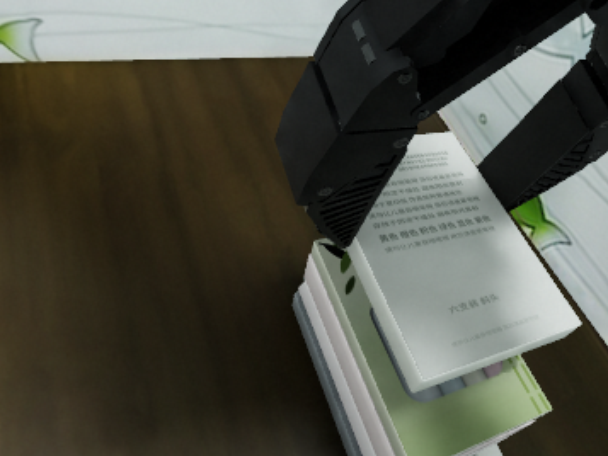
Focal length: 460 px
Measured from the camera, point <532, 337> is 16.1 cm away.
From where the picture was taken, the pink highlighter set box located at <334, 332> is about 22.8 cm away.
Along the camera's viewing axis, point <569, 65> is 29.8 cm out.
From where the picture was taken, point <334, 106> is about 12.3 cm away.
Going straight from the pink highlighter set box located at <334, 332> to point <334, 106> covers 13.5 cm.
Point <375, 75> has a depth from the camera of 10.5 cm.
